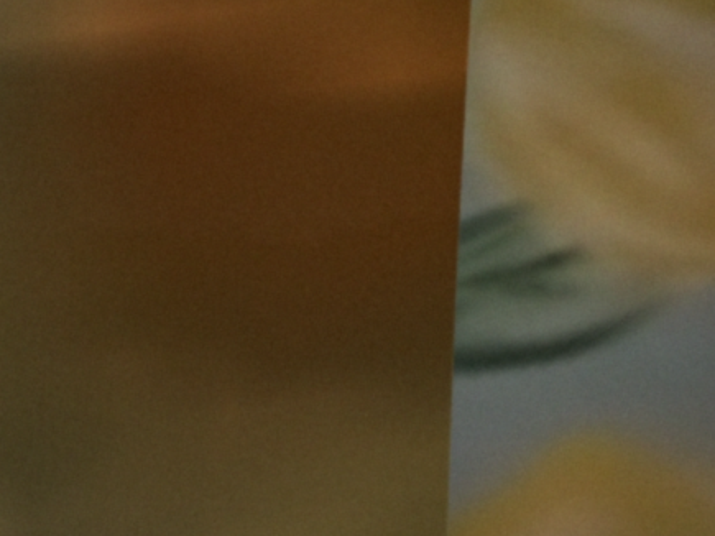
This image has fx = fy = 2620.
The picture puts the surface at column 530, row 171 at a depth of 395 mm.
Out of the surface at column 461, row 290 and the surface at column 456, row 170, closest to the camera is the surface at column 456, row 170.
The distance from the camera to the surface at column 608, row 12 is 425 mm.
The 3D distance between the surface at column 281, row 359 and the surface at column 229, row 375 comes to 6 mm.
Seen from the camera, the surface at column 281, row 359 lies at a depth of 269 mm.
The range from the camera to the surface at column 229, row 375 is 269 mm.
